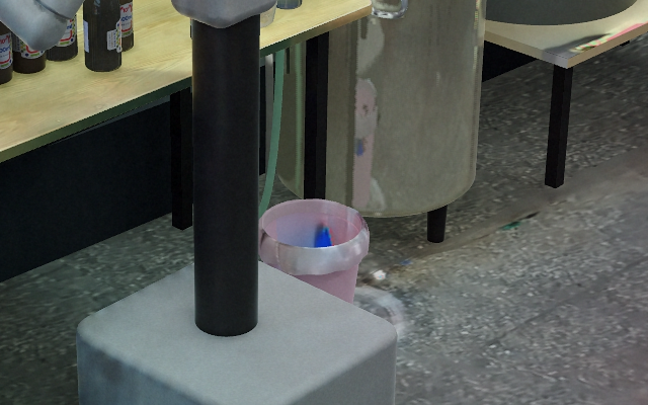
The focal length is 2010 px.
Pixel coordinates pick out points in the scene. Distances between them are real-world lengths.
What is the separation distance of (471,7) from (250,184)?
1011 millimetres

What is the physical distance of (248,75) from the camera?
380.6cm

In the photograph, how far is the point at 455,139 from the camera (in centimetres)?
482.7

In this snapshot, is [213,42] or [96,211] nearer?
[213,42]

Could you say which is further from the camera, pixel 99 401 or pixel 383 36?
pixel 383 36

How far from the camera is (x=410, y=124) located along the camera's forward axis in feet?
15.53

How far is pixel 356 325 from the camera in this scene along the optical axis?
13.466 ft

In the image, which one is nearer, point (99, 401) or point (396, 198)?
point (99, 401)

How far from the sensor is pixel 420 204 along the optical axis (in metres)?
4.85

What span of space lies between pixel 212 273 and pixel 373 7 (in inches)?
34.81

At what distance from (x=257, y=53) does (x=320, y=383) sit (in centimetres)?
65.9

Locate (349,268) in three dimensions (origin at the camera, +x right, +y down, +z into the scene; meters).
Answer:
(0.057, 0.147, 4.449)

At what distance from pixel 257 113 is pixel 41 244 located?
112.2cm

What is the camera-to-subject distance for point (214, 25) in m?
3.71

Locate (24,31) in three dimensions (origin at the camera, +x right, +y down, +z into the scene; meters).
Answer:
(-0.523, -0.298, 3.507)

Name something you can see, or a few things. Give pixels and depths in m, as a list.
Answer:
- brown beer bottle (101, 49): 4.044 m

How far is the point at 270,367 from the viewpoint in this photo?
395.8 centimetres

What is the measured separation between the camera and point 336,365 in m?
3.97
